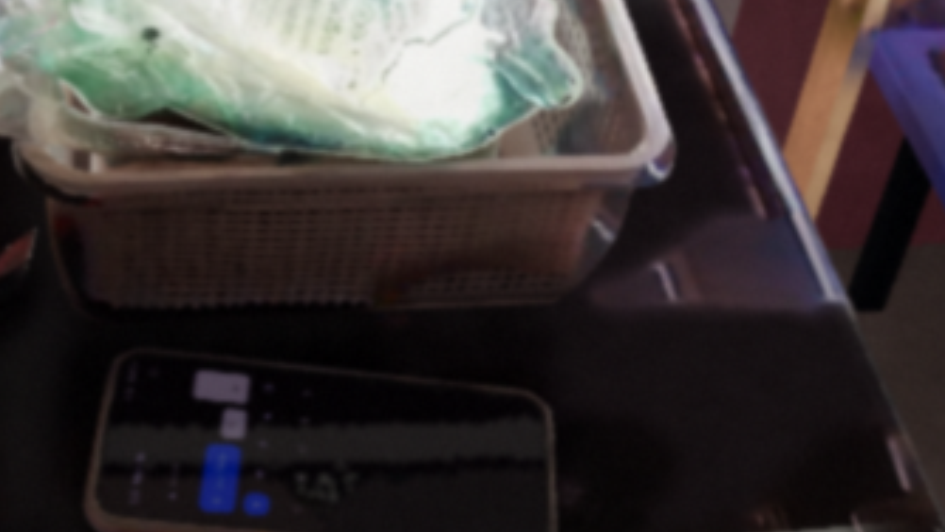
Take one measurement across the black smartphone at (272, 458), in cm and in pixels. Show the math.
True span ~ 16.3 cm
Edge pixels: (96, 439), (553, 490)
Span in pixels = sqrt((553 - 96)**2 + (490 - 439)**2) = 460 px
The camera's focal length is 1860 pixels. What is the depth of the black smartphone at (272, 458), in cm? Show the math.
Depth = focal length * true span / span in pixels = 1860 * 16.3 / 460 = 65.9 cm
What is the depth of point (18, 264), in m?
0.71
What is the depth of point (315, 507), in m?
0.64
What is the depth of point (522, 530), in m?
0.65
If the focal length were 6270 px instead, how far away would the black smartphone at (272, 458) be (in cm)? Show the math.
Depth = focal length * true span / span in pixels = 6270 * 16.3 / 460 = 222.2 cm
